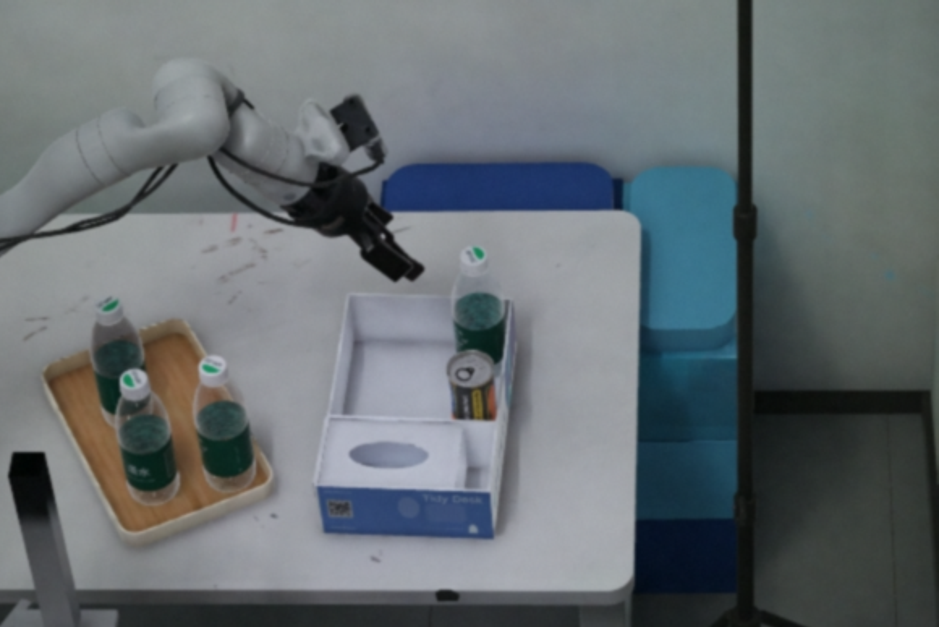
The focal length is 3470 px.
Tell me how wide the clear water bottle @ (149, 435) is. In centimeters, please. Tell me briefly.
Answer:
The real-world width of the clear water bottle @ (149, 435) is close to 6 cm.
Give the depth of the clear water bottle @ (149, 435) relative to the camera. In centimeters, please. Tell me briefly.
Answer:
The estimated depth of the clear water bottle @ (149, 435) from the camera is 387 cm.
